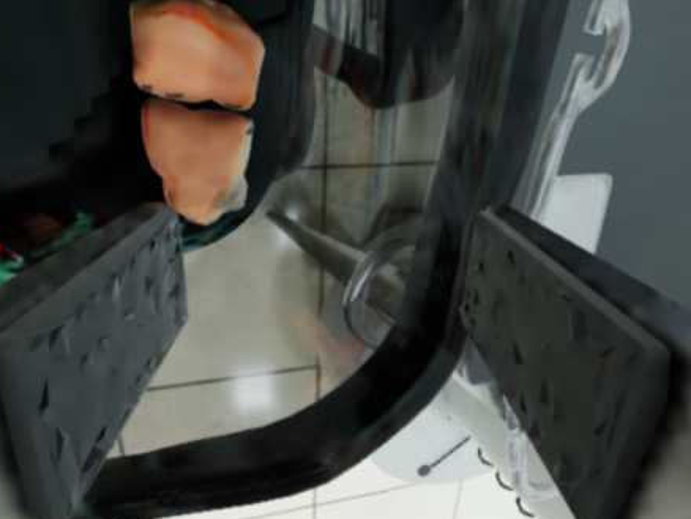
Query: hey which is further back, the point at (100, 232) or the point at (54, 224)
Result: The point at (54, 224)
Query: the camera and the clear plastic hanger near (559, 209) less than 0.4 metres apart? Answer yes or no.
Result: Yes
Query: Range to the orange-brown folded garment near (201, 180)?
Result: About 0.301 metres
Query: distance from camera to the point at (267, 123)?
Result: About 0.342 metres
